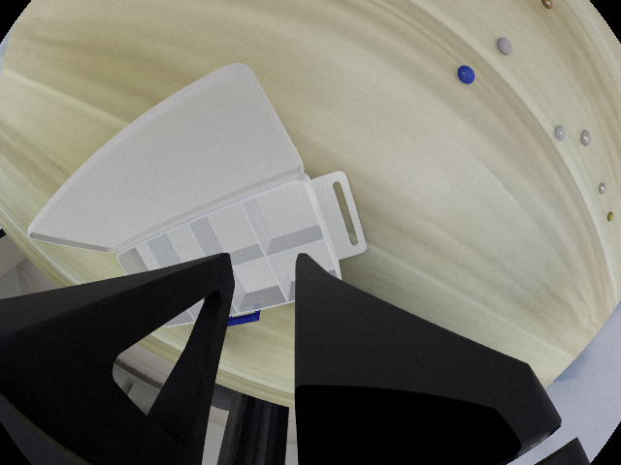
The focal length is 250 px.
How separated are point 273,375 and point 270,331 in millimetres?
61

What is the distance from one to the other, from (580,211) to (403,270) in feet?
0.636

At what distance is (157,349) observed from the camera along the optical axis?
19.6cm

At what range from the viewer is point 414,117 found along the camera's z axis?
116mm

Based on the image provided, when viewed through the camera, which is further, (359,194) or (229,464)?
(229,464)

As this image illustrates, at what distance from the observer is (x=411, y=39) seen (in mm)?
98

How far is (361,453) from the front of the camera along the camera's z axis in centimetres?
3.3

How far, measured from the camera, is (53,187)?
0.130 m

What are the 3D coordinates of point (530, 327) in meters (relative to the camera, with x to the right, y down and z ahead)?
(0.243, 0.106, 0.187)

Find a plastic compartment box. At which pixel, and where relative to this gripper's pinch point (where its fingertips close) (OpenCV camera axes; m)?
(214,158), offset (-0.018, -0.040, -0.004)

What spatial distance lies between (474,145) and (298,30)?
118mm

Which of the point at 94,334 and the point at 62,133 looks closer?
the point at 94,334

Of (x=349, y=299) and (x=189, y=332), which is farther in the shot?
(x=189, y=332)

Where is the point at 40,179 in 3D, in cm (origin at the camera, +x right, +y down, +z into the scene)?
(-24.4, -4.8, 12.7)

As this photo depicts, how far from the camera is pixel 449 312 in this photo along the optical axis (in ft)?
0.558

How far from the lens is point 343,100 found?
114 mm

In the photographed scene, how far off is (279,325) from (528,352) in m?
0.313

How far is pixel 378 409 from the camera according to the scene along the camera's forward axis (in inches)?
1.03
